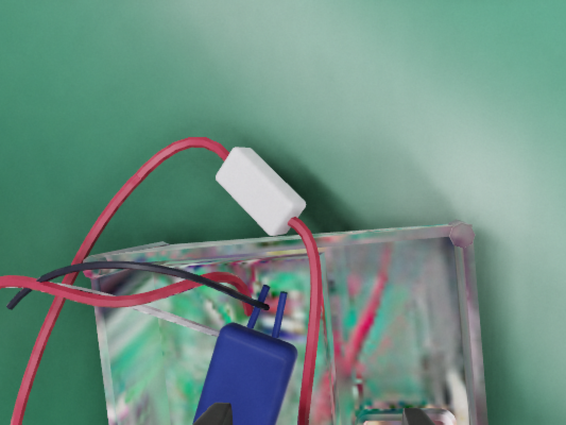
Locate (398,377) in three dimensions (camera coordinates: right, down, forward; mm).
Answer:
(27, 38, 147)

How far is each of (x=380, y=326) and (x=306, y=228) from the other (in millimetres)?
38

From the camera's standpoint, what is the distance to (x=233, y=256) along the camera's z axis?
15.5cm

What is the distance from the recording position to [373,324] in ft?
0.48

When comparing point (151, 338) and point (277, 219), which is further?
point (151, 338)

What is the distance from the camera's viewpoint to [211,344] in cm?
14.8

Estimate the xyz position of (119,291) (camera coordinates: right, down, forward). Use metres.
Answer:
(-0.035, 0.017, 0.138)

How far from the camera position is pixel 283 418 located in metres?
0.14

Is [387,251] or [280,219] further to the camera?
[387,251]

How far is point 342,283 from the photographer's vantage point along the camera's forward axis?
0.15 metres

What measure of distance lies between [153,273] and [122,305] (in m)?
0.03

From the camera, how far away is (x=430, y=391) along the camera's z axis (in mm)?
145

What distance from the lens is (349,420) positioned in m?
0.15

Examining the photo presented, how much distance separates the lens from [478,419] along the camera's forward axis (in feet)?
0.41

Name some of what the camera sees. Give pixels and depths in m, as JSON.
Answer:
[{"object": "blue plug", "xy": [254, 368], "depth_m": 0.138}]

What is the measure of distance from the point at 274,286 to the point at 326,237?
0.077 feet
